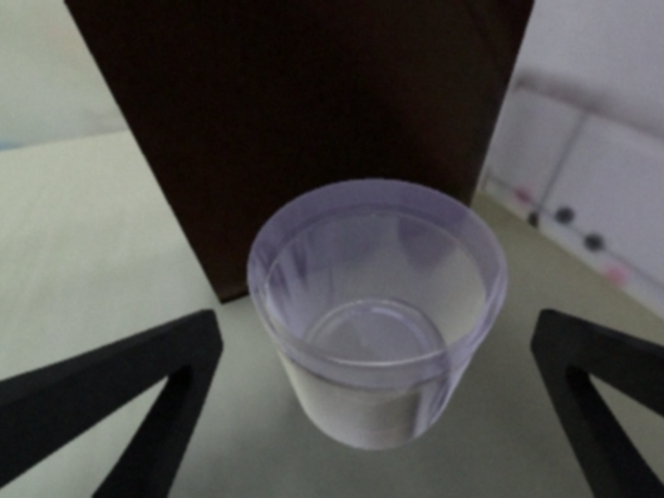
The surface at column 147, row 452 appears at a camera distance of 6.6 cm.
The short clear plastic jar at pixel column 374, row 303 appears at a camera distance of 7.9 cm.
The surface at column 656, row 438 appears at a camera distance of 11.3 cm.
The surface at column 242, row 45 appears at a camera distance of 11.1 cm.
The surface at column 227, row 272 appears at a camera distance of 17.4 cm.
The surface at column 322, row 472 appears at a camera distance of 12.3 cm.
